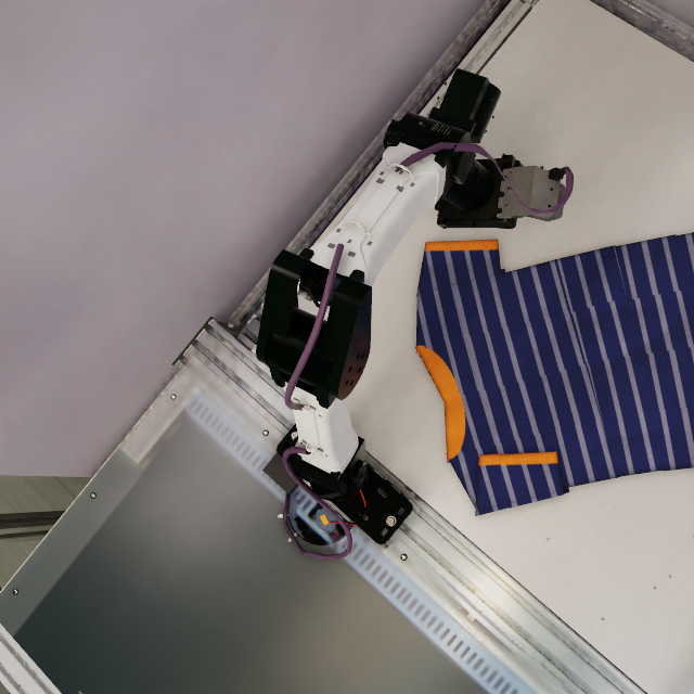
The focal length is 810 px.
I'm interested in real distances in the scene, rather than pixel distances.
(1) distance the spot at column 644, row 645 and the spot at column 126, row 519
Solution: 28.5 inches
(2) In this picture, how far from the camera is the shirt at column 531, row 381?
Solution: 42.4 inches
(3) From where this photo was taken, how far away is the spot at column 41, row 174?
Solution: 29.5 inches
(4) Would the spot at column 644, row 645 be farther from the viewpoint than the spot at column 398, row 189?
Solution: Yes
